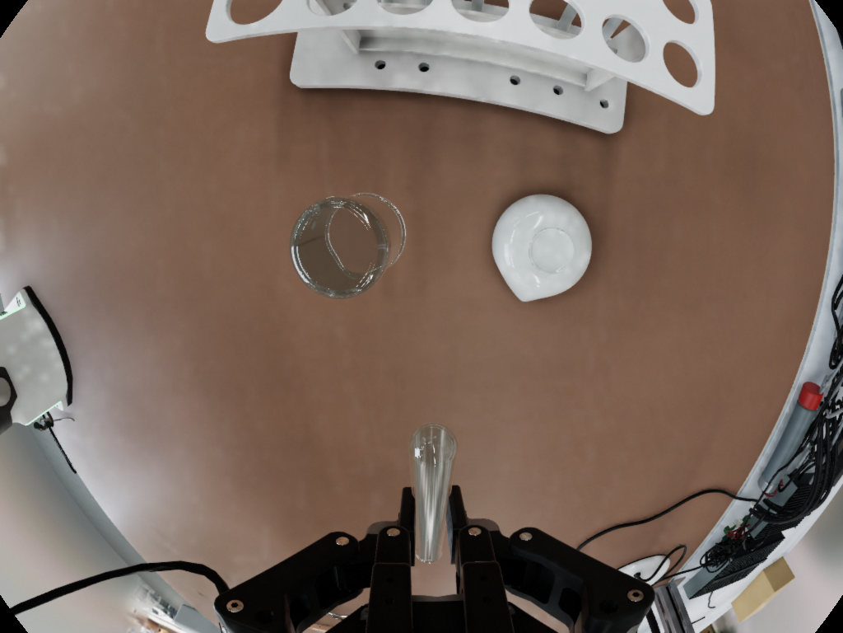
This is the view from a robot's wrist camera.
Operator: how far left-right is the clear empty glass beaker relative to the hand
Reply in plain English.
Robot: It comes to 50 mm to the left.
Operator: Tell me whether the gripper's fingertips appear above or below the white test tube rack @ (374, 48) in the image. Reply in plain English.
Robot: The gripper's fingertips appear below the white test tube rack @ (374, 48) in the image.
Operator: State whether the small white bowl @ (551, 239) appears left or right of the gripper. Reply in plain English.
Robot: Looks like right.
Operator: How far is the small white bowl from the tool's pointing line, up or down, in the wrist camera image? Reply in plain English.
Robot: Offset is 136 mm up.
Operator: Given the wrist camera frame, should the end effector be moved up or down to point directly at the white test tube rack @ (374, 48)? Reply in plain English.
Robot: Up, in its own frame.
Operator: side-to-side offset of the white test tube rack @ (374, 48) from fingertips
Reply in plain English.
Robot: Roughly 32 mm to the left.
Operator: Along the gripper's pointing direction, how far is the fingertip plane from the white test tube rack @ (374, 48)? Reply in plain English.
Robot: Approx. 17 mm.
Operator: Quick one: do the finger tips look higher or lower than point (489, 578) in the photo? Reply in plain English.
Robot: The finger tips are higher in the photo.
